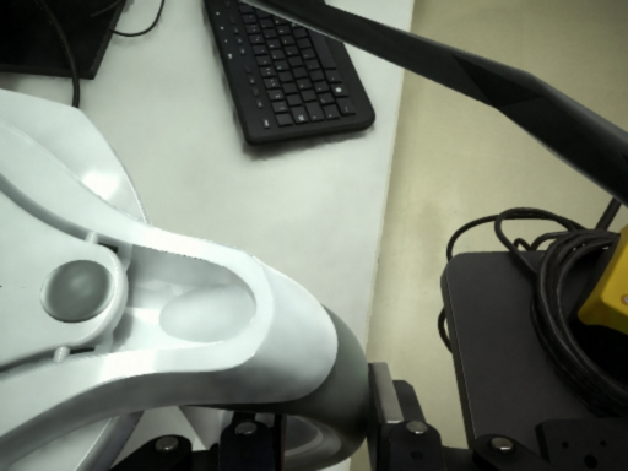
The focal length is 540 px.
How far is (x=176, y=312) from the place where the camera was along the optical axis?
0.412 feet

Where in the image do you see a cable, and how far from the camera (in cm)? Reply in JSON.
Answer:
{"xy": [75, 88], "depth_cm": 63.5}

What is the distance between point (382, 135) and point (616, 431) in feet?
1.26

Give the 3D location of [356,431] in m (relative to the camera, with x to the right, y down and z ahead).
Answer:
(0.012, 0.056, 0.157)

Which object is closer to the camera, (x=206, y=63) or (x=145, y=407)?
(x=145, y=407)

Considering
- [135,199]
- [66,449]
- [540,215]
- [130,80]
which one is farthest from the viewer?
[130,80]

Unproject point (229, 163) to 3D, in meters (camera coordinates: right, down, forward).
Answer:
(-0.094, -0.080, 0.606)

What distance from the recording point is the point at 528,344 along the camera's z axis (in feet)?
1.32

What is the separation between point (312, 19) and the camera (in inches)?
2.45

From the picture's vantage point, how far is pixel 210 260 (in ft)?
0.41

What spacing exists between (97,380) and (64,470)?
0.061ft

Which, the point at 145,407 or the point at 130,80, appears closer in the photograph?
the point at 145,407

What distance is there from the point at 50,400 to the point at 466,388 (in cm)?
33.3

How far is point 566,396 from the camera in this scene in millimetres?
384

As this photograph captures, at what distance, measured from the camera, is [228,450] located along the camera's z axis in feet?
0.40

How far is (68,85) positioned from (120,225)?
0.62 meters

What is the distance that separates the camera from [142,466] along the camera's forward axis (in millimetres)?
119

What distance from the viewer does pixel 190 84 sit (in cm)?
66.5
